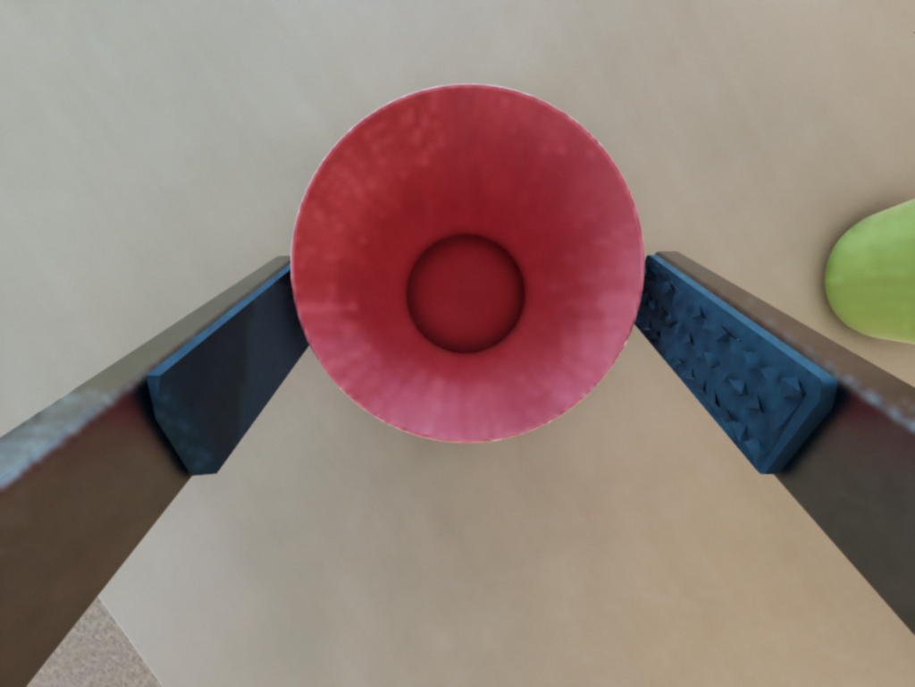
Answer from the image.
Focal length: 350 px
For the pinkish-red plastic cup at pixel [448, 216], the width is 8 cm.
